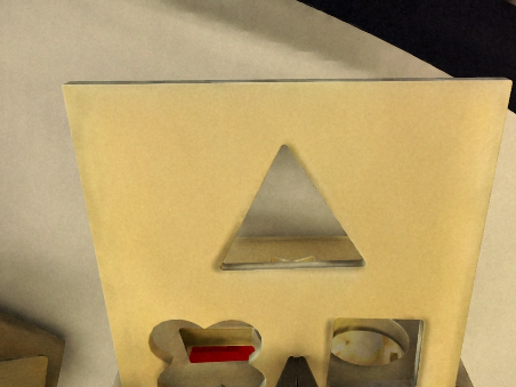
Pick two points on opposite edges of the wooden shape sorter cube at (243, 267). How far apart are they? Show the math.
Physical size: about 12.2 cm
Edge pixels: (98, 267), (476, 267)
Size in the image = 476 - 98 = 378 px
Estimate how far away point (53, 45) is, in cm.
25.1
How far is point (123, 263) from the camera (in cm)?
15.8
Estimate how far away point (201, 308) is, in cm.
16.6
